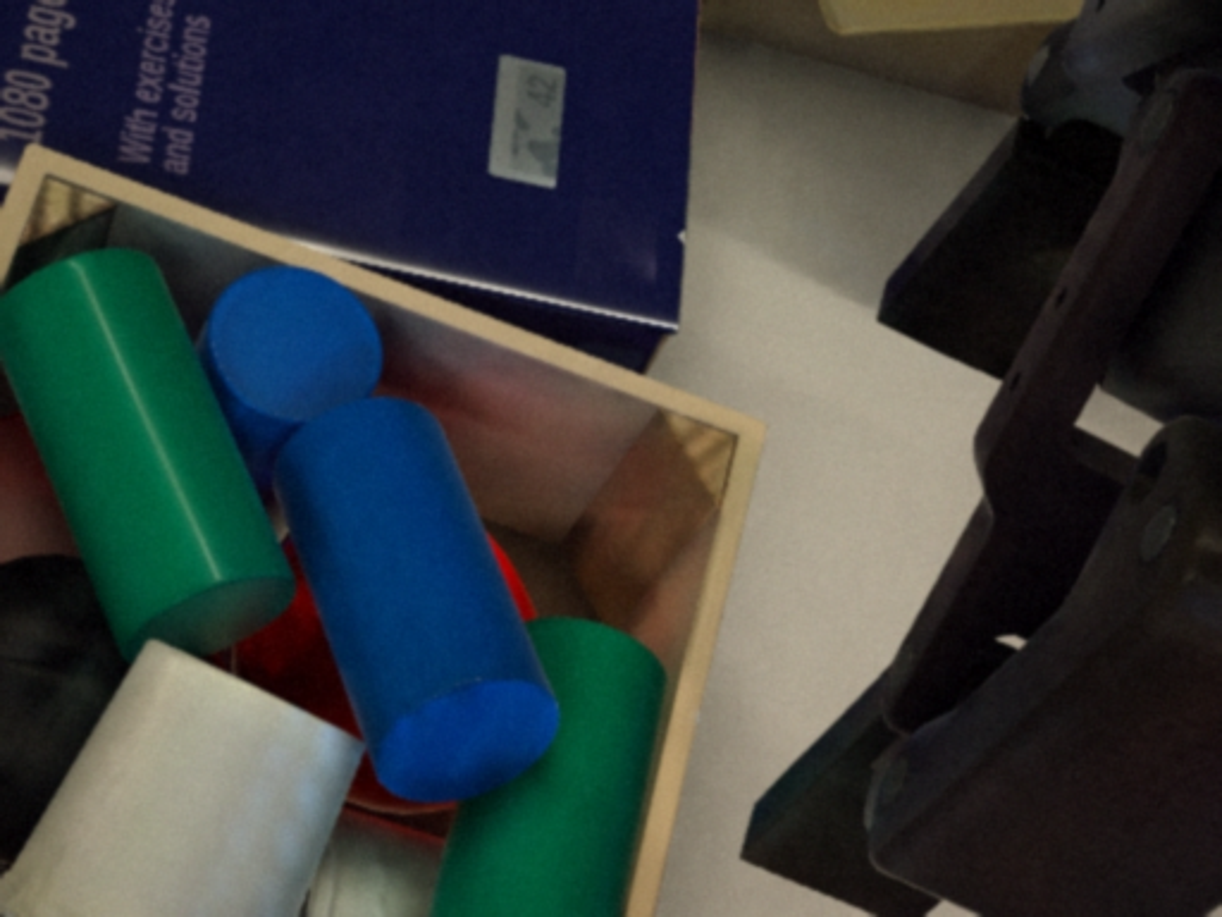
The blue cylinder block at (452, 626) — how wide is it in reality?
Approximately 1 inch.

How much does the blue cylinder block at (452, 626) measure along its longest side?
It comes to about 3 inches.

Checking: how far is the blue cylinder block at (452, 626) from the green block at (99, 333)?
Roughly 3 inches in a straight line.

